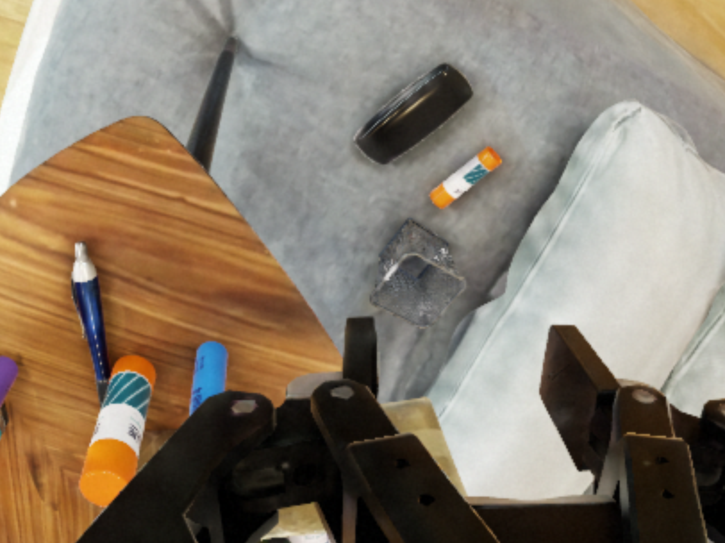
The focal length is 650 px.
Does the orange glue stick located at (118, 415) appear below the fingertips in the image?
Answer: Yes.
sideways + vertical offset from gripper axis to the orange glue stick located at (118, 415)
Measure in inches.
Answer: It's 6.1 inches left and 4.0 inches down.
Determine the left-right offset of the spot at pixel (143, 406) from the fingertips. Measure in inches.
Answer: Just about 5.8 inches left.
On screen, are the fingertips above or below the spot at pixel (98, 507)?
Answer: The fingertips appear above the spot at pixel (98, 507) in the image.
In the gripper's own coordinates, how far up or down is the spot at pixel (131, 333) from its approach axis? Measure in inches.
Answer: You'd move 3.1 inches down.
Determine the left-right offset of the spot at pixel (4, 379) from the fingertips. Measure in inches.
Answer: Just about 9.4 inches left.
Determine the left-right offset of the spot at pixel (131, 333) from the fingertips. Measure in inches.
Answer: Just about 6.4 inches left.
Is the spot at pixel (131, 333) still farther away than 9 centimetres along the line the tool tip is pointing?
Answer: Yes
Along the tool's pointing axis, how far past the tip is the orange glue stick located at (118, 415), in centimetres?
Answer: Roughly 13.1 centimetres ahead of the tips.
